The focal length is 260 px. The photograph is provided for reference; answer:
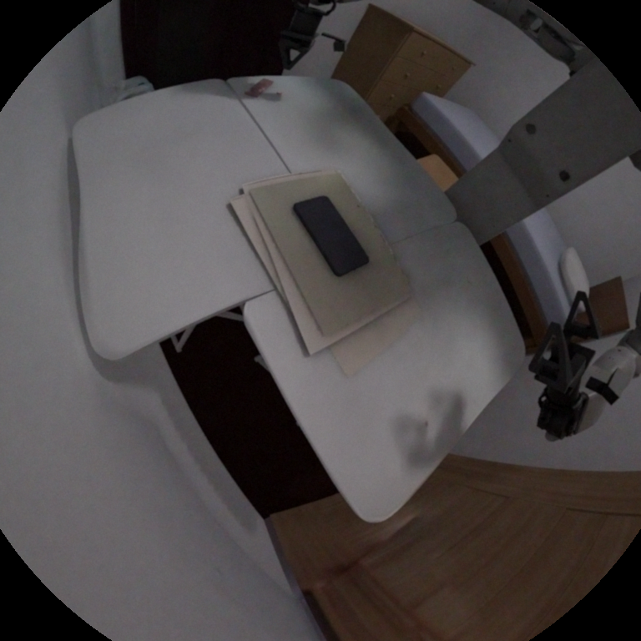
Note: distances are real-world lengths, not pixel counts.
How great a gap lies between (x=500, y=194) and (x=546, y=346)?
1.526 ft

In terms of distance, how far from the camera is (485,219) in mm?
572

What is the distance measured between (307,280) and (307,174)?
0.21 metres

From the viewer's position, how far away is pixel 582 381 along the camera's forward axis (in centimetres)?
29.7

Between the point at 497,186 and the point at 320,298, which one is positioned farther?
the point at 497,186

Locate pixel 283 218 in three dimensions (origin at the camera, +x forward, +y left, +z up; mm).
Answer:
(373, 56, 153)

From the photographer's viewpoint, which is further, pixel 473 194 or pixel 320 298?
pixel 473 194

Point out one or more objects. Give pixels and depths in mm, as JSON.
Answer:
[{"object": "phone", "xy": [338, 238], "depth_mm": 387}]

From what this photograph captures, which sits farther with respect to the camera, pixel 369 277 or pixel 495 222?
pixel 495 222

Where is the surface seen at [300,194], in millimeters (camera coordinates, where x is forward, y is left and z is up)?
(395, 32, 205)

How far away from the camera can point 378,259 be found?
16.33 inches

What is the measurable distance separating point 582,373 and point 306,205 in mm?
482

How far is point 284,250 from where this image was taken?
35.9cm

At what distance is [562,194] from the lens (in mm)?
332

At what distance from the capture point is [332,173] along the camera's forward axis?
1.434 feet

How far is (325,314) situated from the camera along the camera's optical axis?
35.7 cm

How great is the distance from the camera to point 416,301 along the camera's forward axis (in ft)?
1.43

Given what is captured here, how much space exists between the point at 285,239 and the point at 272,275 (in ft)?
0.19
